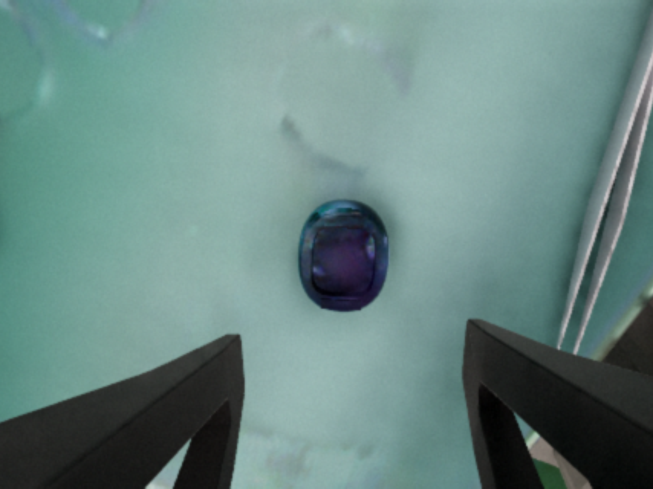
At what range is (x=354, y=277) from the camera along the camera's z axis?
0.163 metres

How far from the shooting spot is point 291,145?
0.508 feet

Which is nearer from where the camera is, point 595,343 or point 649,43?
point 649,43

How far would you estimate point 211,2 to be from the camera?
0.465 feet

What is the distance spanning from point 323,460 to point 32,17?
5.96 inches

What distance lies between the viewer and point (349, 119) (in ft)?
0.497

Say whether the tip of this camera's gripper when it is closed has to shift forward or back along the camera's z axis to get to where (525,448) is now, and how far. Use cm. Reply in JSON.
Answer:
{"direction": "back", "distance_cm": 2.1}

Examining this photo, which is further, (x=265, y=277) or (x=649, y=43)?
(x=265, y=277)

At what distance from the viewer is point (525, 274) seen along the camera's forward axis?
16.7 centimetres

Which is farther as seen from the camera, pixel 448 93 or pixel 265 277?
pixel 265 277

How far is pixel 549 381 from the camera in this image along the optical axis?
0.075 meters

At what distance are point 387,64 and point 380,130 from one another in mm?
16

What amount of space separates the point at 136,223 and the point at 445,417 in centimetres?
11.0

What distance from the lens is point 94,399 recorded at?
0.247ft

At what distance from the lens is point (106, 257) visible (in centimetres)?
17.0

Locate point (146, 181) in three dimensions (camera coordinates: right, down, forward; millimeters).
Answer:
(-47, -17, 160)

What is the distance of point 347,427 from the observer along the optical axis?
7.56 inches

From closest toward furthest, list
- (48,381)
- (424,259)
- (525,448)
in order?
(525,448) < (424,259) < (48,381)

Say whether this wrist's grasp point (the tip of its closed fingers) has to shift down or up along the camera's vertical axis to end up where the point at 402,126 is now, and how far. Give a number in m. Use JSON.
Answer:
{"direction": "up", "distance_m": 0.053}

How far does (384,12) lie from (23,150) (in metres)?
0.098

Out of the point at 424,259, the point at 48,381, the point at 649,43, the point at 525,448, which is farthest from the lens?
the point at 48,381

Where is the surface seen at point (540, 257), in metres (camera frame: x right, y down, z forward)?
(0.059, 0.004, 0.165)

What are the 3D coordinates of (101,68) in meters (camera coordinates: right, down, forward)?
(-0.055, -0.043, 0.149)

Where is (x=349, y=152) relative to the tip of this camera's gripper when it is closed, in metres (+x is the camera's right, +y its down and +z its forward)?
(0.000, -0.046, 0.031)

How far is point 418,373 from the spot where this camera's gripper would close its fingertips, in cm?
6.4

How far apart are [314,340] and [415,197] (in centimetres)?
5.3

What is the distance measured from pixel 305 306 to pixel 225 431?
67 mm
